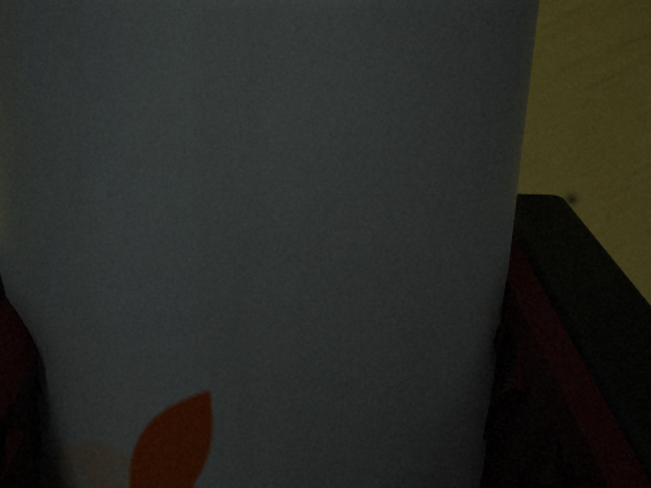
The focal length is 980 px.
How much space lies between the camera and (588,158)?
0.358 meters

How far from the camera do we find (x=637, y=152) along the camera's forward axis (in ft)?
1.174

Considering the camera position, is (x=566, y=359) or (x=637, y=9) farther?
(x=637, y=9)

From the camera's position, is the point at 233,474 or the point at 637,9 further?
the point at 637,9

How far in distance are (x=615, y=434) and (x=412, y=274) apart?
13 mm

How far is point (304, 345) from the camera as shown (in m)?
0.049

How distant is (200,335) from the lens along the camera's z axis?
1.90 inches

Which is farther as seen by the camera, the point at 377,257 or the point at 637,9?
the point at 637,9

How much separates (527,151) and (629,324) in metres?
0.312

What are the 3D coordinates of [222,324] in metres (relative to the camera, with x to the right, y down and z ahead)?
(-0.005, 0.004, 0.048)

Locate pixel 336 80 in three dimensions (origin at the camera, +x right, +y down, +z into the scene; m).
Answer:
(0.001, -0.008, 0.045)

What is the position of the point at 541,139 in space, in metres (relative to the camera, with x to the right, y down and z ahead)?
(0.080, -0.038, 0.361)

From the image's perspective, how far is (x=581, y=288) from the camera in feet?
0.193

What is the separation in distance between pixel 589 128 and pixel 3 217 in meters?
0.331

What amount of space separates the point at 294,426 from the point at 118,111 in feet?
0.059

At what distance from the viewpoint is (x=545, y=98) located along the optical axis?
0.366 meters

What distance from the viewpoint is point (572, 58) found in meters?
0.372

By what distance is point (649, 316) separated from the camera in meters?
0.056

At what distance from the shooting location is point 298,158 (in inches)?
1.81
